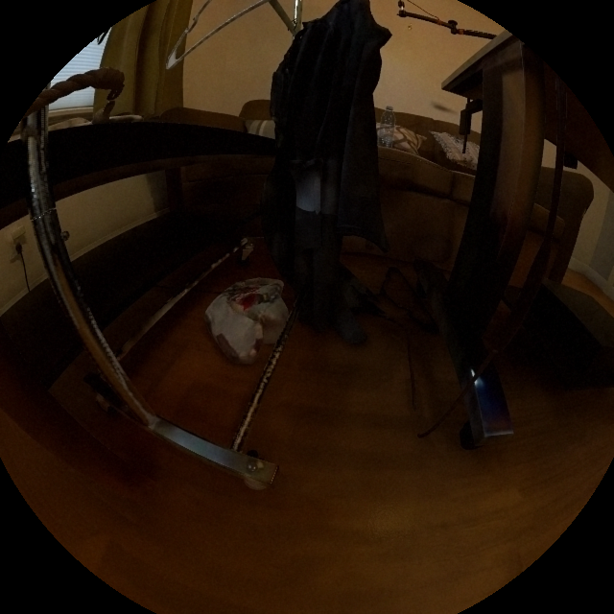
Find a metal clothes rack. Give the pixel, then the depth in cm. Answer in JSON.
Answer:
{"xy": [52, 257], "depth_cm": 9.9}

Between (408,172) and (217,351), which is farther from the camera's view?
(408,172)

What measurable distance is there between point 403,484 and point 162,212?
170.3cm

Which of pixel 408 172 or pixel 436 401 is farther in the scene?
pixel 408 172

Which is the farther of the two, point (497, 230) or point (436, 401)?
point (436, 401)

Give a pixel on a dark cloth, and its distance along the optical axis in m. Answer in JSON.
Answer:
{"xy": [315, 146], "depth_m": 0.405}

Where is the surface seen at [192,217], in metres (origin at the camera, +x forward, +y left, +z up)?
(0.677, 0.379, 0.296)

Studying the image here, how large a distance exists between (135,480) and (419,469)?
0.438m

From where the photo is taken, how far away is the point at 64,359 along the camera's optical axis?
0.569ft

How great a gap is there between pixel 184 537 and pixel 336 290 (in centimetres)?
59.4

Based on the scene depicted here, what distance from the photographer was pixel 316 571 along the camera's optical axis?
0.551 feet

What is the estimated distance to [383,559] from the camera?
17.6cm

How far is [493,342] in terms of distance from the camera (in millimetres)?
555

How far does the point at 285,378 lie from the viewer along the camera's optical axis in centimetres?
45.8

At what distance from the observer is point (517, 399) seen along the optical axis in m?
0.380

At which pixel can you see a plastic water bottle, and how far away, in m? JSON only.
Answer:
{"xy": [387, 130], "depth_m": 0.715}

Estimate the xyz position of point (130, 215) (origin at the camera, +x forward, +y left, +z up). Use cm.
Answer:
(99.7, 99.1, 51.6)

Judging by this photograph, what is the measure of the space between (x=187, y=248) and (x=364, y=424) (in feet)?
1.580

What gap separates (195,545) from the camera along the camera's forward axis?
179 mm

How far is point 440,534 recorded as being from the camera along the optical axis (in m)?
0.191
